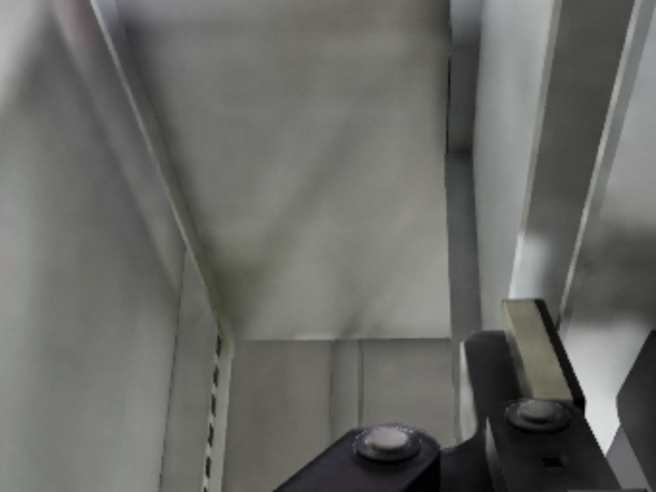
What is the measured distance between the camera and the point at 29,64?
529mm

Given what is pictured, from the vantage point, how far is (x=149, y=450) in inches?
28.98

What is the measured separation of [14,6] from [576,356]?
1.394ft

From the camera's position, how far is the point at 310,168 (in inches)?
26.17

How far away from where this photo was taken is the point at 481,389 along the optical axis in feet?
0.462

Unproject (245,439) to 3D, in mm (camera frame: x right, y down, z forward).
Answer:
(-68, 159, 849)

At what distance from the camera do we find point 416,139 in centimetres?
63.6

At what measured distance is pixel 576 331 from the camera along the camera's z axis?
0.485 ft

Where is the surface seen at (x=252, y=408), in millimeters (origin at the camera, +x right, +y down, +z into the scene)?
(-62, 136, 863)

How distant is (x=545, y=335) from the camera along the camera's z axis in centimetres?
14.8

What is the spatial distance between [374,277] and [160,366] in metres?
0.173

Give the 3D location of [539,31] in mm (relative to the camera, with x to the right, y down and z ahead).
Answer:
(61, -62, 300)

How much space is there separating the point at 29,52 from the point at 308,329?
1.290ft

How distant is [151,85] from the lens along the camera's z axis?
602 millimetres

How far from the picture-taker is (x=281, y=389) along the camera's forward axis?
34.25 inches
